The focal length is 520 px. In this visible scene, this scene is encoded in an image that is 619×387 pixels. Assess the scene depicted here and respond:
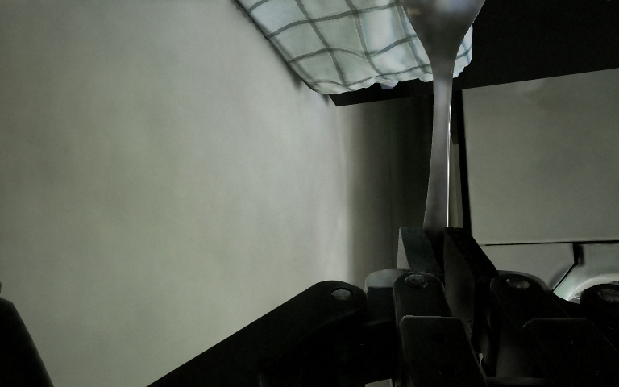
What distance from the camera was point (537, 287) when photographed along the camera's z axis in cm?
11.9

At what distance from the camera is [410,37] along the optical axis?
0.40m

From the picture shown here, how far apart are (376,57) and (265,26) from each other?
0.294ft

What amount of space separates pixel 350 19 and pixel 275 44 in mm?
68

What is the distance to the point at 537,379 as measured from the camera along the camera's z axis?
9.1 cm

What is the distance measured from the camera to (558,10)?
40.1cm

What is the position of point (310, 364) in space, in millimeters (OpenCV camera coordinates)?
(0, 40, 124)

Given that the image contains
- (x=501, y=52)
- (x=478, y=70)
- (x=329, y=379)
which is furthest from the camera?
(x=478, y=70)

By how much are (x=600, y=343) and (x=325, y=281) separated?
57mm

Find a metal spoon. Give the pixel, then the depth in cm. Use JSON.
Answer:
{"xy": [433, 22], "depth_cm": 17.1}

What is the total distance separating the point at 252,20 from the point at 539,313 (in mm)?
329

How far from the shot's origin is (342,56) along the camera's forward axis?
43.0 cm

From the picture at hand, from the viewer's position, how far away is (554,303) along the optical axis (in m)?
0.11

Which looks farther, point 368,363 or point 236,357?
point 368,363

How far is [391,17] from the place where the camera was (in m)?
0.38

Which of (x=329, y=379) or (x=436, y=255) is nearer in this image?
(x=329, y=379)

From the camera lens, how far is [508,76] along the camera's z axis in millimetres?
495

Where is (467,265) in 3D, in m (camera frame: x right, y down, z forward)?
(0.041, 0.019, 0.137)
